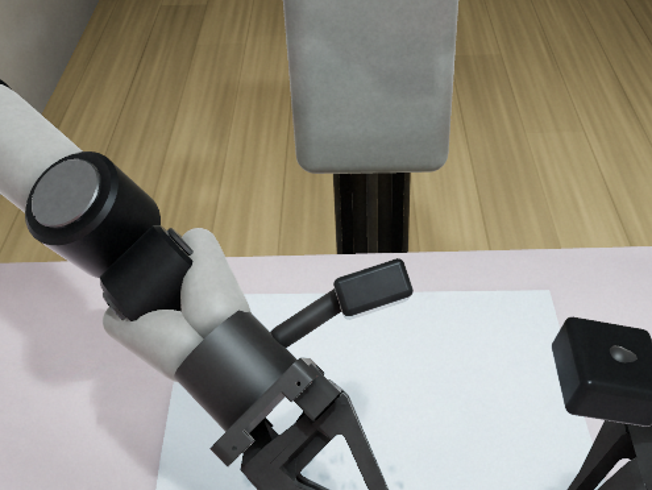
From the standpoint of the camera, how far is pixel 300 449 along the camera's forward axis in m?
0.447

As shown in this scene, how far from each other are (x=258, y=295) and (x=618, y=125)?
175.4cm

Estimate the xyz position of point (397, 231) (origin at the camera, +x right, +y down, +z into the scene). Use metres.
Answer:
(0.096, -0.019, 1.104)

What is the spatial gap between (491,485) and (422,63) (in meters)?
0.427

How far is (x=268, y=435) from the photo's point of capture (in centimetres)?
47.9

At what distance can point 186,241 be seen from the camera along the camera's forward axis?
1.647 feet

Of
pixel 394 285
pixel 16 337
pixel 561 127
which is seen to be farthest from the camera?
pixel 561 127

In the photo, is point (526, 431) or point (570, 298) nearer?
point (526, 431)

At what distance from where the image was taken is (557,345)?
0.371 metres

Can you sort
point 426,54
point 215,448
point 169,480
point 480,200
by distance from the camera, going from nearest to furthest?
point 215,448 < point 169,480 < point 426,54 < point 480,200

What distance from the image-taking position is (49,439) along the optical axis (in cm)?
60.2

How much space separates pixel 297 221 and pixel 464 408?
136.5 cm

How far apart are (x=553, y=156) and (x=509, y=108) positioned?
24.6 centimetres

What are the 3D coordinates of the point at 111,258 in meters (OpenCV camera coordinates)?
(-0.131, 0.008, 0.506)

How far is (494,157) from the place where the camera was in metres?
2.104

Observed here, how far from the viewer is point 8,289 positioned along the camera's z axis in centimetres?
72.2

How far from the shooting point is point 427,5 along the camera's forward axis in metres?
0.765

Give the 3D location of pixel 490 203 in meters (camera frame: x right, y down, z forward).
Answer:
(0.398, -0.100, 1.963)

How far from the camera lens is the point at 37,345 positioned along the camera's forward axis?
671mm

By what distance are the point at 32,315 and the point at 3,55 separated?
5.232 ft

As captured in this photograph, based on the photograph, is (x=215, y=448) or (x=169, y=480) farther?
(x=169, y=480)

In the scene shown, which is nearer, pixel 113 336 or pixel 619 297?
pixel 113 336

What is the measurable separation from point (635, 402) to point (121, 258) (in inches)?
11.89
